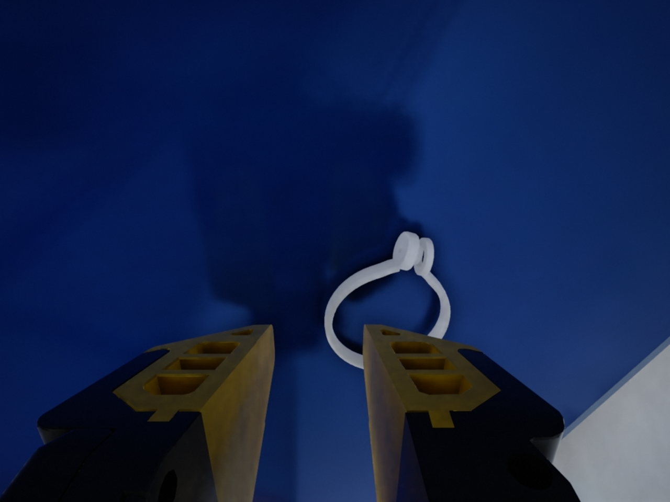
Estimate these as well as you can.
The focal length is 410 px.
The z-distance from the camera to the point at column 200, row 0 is 3.7 in.
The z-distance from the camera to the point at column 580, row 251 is 5.5 in.
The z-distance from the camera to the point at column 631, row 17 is 4.2 in.
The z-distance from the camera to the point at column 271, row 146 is 4.4 in.
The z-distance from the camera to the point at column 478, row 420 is 2.6 in.
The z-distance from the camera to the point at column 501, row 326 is 6.0 in.
